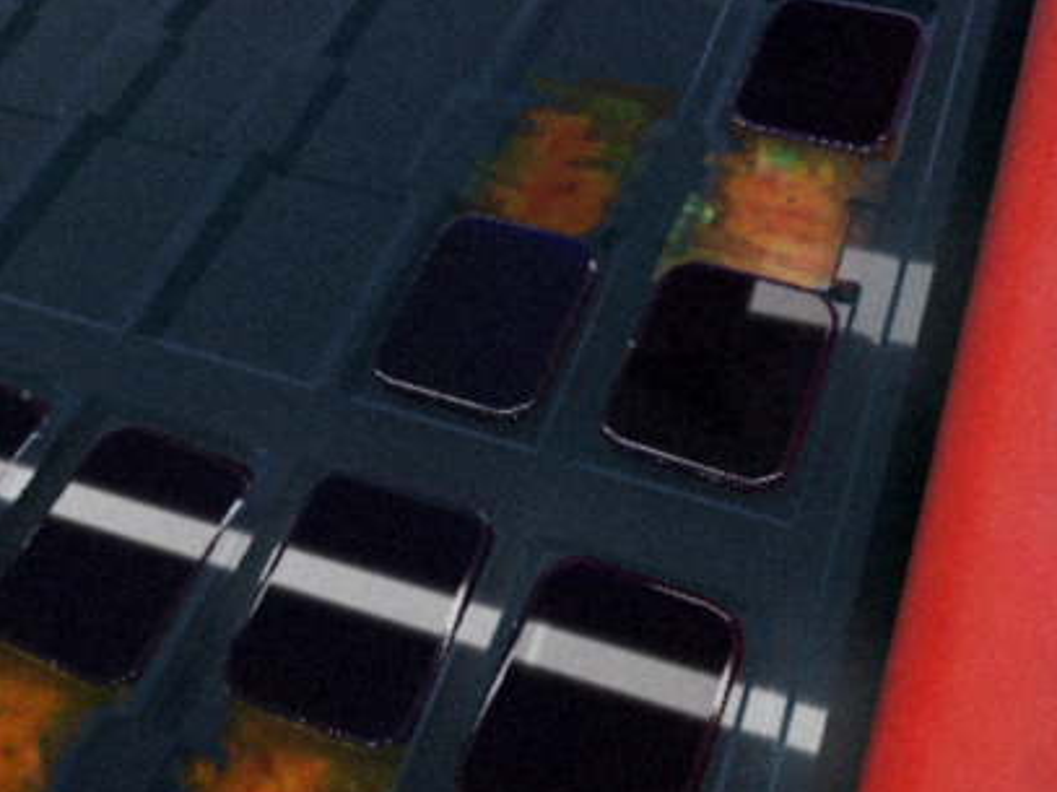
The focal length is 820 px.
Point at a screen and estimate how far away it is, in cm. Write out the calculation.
Location: (572, 782)
Endpoints: (496, 668), (708, 762)
Span in pixels = √((708 - 496)² + (762 - 668)²) = 232 px
Actual span ≈ 3.3 cm
Distance = focal length · actual span / span in pixels = 820 · 3.3 / 232 = 11.7 cm
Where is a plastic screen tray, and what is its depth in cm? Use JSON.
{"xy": [183, 255], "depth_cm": 15.5}
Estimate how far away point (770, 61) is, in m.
0.166
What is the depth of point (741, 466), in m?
0.129
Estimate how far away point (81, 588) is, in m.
0.130
